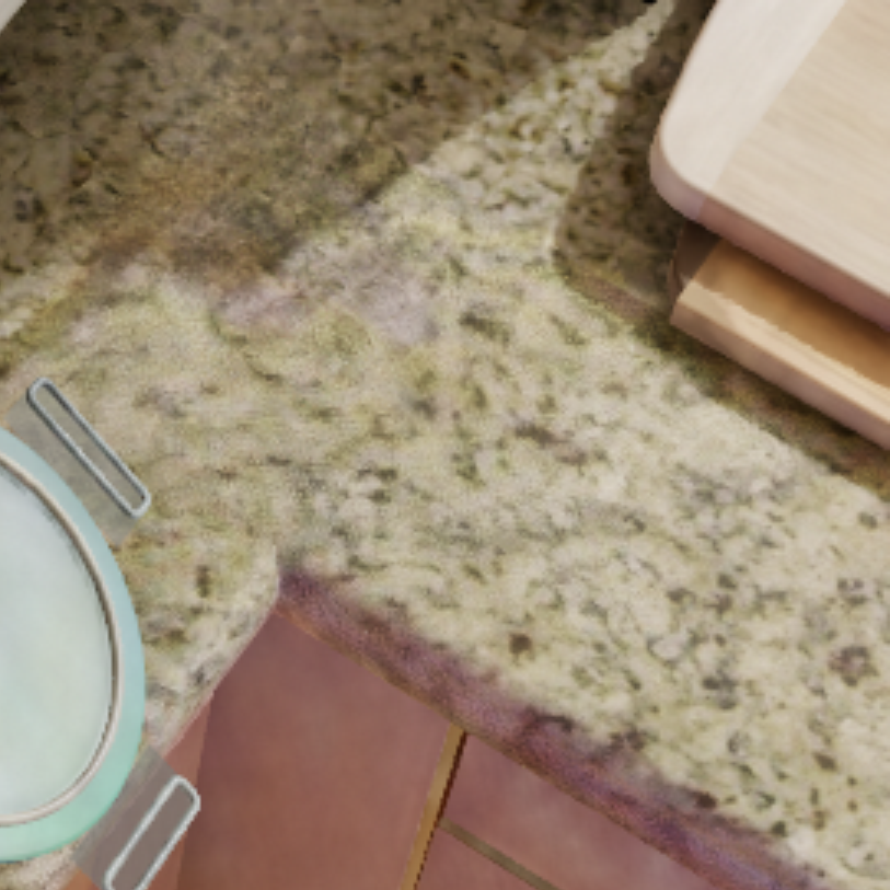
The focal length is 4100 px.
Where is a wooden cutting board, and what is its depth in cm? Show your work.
Location: (819, 369)
Endpoints: (762, 377), (813, 289)
Size in pixels = √((813 − 762)² + (377 − 289)²) = 102 px
Physical size ≈ 3.6 cm
Depth = focal length × physical size / size in pixels = 4100 × 3.6 / 102 = 144.7 cm
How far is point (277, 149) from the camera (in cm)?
146.7
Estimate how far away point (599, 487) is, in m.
1.404
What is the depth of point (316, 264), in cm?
144.4
